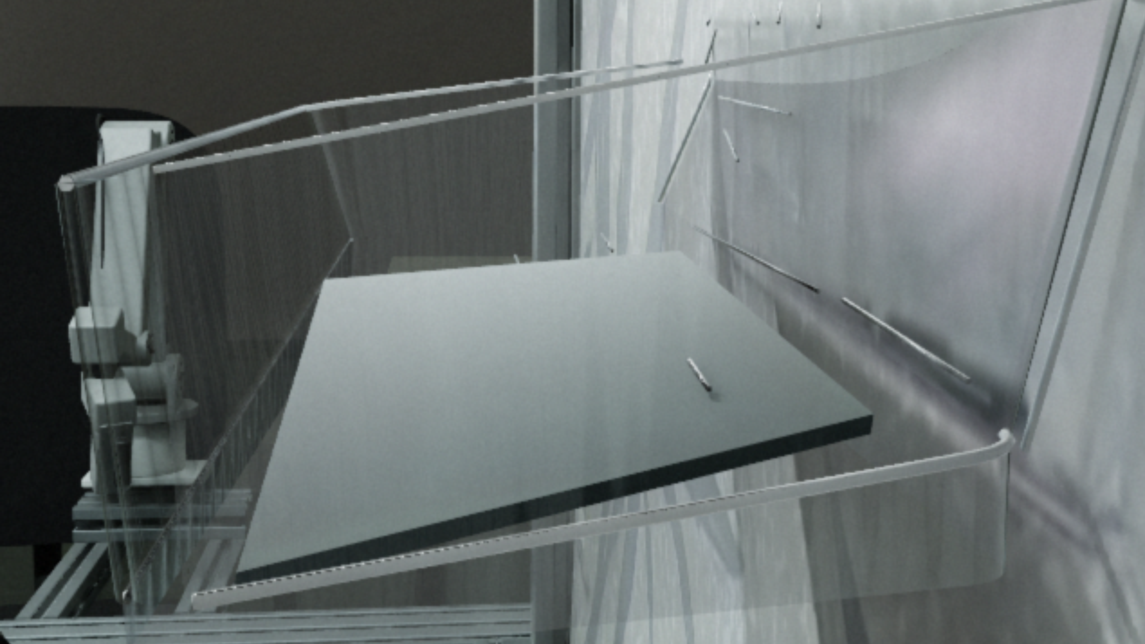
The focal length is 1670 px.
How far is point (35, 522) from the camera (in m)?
2.11
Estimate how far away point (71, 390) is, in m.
2.13
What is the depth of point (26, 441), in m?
2.12
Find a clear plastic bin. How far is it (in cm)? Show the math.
Location: (258, 376)
Endpoints: (85, 388), (1051, 285)
Size in pixels = sqrt((1051 - 85)^2 + (388 - 285)^2) = 971 px
Real size ≈ 12.1 cm
Depth = focal length * real size / size in pixels = 1670 * 12.1 / 971 = 20.8 cm
